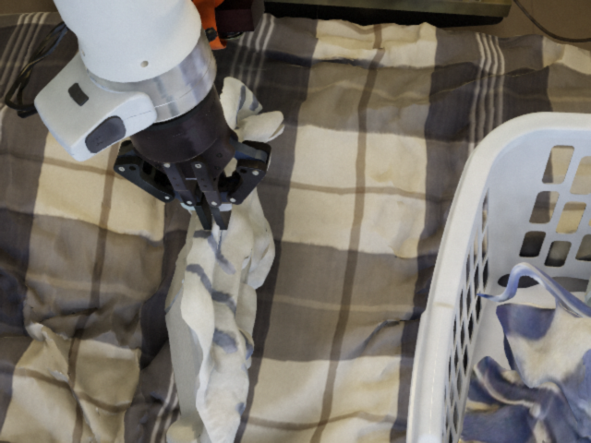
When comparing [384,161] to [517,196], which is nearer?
[517,196]

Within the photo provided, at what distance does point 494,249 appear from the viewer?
1.275m

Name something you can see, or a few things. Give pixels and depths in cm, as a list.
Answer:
- white laundry basket [523,140]: 114.5 cm

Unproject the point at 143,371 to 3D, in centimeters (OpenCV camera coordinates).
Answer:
(-16.2, 16.0, 125.0)

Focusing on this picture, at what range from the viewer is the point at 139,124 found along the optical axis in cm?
82.9

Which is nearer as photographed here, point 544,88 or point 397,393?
point 397,393

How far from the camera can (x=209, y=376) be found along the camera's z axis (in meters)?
1.002

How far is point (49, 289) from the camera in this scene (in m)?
1.288

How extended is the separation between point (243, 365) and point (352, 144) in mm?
432

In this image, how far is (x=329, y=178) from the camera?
1.383 m

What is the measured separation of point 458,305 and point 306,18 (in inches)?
22.53

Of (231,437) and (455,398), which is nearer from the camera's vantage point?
(231,437)

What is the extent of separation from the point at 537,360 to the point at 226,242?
0.333 meters

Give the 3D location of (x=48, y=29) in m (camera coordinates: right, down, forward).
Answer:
(-0.318, -0.246, 1.508)

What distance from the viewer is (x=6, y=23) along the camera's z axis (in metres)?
1.532

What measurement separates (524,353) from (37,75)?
0.696m

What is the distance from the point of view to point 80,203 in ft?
4.394

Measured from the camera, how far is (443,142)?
54.96 inches
